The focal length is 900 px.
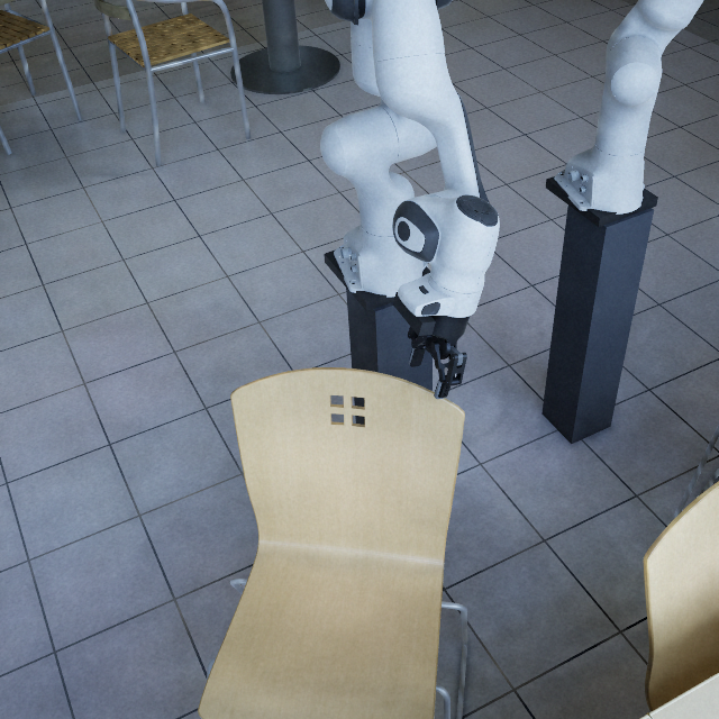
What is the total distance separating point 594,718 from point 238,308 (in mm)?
1750

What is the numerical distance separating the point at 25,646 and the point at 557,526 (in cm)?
135.6

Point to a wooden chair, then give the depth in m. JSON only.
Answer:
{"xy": [326, 512], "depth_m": 1.744}

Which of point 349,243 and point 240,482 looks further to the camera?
point 240,482

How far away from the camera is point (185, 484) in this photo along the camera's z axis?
2.504m

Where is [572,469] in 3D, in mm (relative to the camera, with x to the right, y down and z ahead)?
(589, 303, 2480)

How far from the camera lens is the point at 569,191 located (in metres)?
2.128

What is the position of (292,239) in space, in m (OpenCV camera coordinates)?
(-0.252, -0.451, 3.381)

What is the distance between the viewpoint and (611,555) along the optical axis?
2.263 metres

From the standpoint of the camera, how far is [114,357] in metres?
2.922

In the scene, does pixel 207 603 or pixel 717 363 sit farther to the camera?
pixel 717 363

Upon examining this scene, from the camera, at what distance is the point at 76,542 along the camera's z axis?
93.48 inches

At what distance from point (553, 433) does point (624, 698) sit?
0.806 m

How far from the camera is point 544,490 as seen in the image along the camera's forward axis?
242.9cm

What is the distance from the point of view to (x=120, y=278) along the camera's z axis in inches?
127.95

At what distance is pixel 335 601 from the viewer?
66.94 inches

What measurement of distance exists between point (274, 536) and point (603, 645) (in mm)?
850

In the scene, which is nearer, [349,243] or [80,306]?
[349,243]
